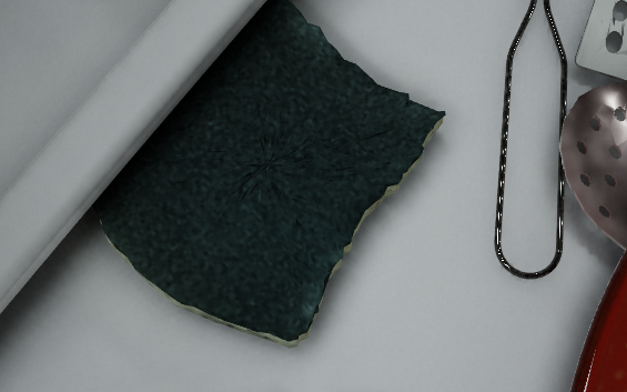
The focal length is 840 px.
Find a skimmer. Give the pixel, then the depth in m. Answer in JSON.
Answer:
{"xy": [617, 223], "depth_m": 0.187}

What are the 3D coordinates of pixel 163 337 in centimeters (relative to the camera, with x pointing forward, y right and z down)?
(18.8, -3.4, 3.2)

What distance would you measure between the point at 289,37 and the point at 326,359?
0.240 ft

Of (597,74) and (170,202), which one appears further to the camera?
(597,74)

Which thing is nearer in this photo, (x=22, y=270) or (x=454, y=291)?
(x=22, y=270)

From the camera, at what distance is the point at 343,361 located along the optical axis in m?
0.188

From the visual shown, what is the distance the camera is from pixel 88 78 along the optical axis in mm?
195

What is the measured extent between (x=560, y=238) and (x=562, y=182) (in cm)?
1.3

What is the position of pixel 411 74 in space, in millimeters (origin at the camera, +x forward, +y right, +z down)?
(205, 24, -30)

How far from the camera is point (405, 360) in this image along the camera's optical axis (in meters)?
0.189

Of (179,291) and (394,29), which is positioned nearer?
(179,291)

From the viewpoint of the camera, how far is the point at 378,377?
0.188 metres

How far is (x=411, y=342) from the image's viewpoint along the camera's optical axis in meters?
0.190

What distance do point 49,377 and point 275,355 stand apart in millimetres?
50

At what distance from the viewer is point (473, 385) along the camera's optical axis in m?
0.188

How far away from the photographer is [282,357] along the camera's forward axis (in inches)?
7.40

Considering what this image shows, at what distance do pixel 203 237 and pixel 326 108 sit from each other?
0.039m

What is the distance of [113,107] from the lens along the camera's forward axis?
167mm
